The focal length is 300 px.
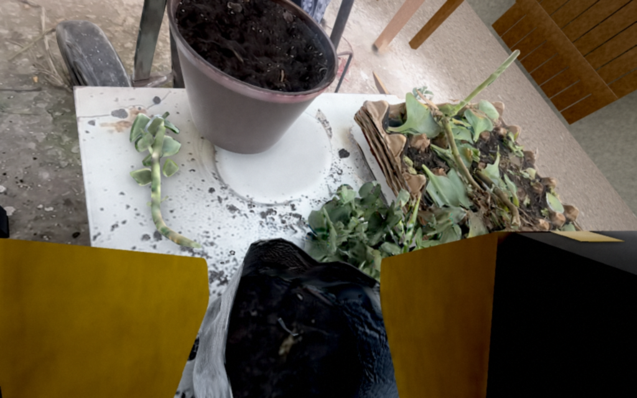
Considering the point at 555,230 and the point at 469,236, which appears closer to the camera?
the point at 469,236

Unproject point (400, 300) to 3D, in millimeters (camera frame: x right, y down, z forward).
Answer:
(18, 22, 64)

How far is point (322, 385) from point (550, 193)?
470mm

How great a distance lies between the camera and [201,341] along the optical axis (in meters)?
0.191

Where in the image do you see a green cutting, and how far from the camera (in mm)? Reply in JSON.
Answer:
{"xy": [158, 147], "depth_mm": 280}

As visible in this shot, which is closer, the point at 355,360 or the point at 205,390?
the point at 205,390

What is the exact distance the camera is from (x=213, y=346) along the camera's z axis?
0.515ft

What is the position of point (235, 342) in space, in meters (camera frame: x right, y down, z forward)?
(-0.052, 0.089, 0.184)

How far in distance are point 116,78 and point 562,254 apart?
63.7 centimetres

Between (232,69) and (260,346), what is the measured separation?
20.7 cm

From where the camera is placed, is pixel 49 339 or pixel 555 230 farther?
pixel 555 230

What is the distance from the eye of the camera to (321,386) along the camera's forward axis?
19.1cm

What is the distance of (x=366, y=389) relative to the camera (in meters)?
0.193

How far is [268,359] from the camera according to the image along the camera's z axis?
0.607 ft

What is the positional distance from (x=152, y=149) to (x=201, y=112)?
0.057 meters

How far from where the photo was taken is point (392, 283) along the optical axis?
0.072m

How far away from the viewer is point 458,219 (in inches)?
11.94

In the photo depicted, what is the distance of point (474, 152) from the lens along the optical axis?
408 mm
